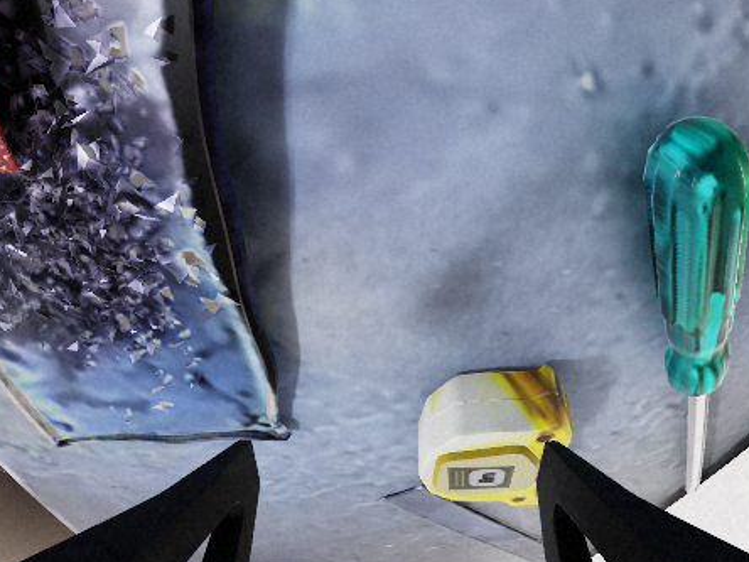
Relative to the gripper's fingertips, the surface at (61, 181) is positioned 0.08m left, 0.07m up and 0.01m forward.
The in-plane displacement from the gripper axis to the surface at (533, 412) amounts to 0.04m right and 0.01m down.
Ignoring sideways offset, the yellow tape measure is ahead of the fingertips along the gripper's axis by 0.03m.
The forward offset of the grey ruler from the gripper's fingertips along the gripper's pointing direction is 0.09m.
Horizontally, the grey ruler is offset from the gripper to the right.
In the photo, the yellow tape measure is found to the right of the gripper.
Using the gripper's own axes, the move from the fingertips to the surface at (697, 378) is 0.09m right, 0.01m up and 0.03m forward.
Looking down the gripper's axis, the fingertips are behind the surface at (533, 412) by 0.03m.
